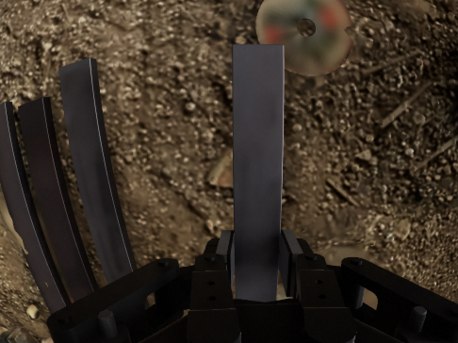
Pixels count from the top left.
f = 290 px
lateral correction for the worn cutting disc located at (x=325, y=42)	right
Wrist image vertical direction from the tool axis for the worn cutting disc located at (x=325, y=42)	up
distance from camera to the worn cutting disc located at (x=325, y=42)	14.8 centimetres
